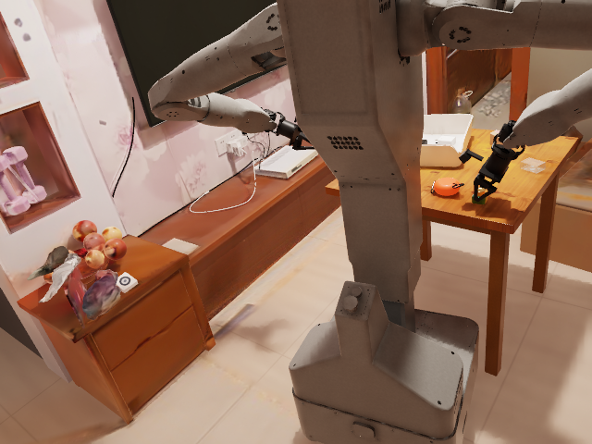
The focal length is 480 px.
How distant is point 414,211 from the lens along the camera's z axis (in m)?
1.302

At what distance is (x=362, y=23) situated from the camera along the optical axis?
2.847 ft

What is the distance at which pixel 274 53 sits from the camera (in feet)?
3.941

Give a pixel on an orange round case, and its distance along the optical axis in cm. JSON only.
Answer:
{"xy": [450, 187], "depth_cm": 151.4}

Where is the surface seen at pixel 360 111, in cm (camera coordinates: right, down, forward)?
(12.9, -22.3, 96.1)

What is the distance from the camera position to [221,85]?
128.2cm

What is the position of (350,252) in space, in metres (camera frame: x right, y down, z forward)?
(0.157, 0.090, 1.381)

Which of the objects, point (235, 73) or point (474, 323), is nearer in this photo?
point (235, 73)

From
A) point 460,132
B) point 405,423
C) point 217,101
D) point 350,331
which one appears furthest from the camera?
point 460,132

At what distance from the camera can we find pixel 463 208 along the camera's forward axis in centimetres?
145.4

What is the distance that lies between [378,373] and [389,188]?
48.3 centimetres

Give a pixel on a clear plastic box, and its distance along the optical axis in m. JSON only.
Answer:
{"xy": [528, 165], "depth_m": 1.578}

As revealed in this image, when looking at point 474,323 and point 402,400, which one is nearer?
point 402,400

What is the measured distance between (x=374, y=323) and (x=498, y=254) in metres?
0.515

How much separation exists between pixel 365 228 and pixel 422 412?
50.2 centimetres

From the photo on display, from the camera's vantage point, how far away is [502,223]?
4.437ft

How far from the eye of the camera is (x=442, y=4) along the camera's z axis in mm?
968

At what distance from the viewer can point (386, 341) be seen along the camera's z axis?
1.306 m

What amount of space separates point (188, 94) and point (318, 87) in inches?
19.23
